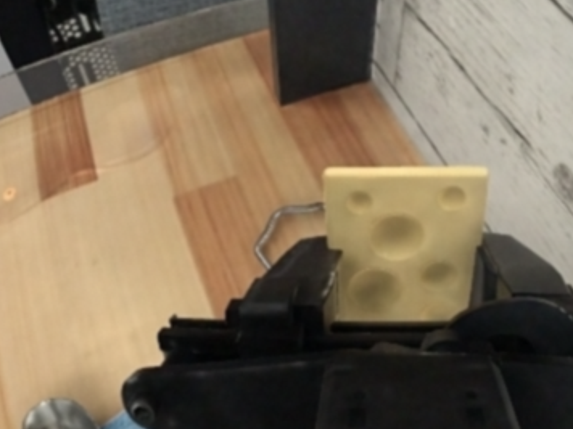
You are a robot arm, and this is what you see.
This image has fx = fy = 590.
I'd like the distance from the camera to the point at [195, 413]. 98 millimeters
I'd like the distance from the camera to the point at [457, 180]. 126 millimeters
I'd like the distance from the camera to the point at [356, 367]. 87 millimeters
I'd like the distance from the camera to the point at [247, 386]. 94 millimeters
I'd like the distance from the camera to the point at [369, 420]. 74 millimeters
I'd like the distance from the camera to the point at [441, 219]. 132 millimeters
